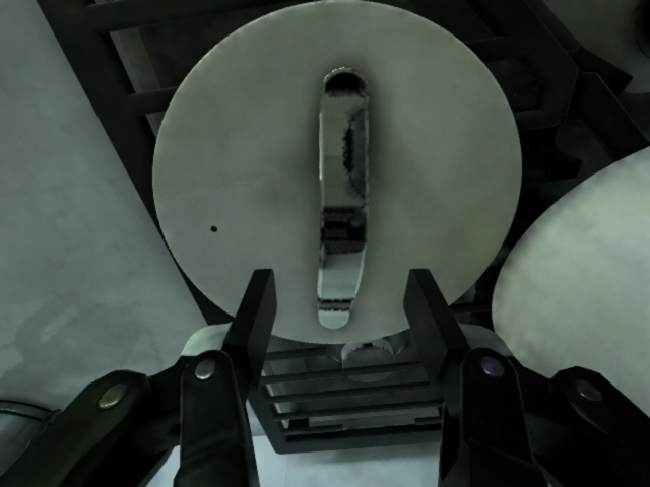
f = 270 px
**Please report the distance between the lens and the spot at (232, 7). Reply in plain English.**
121 mm or so.

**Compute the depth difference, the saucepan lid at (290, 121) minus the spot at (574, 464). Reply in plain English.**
The saucepan lid at (290, 121) is farther by 58 mm.

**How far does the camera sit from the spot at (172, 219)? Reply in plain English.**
I'd estimate 153 mm.

